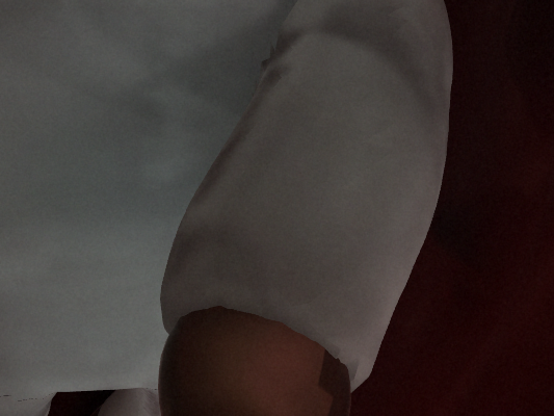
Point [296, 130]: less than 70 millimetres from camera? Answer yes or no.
No.
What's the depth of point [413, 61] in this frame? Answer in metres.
0.144 metres.
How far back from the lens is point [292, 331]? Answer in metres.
0.110 metres.
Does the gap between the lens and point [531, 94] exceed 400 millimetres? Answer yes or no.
No.
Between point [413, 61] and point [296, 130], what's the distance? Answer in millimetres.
35 millimetres.
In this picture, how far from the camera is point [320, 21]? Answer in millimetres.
150 millimetres.
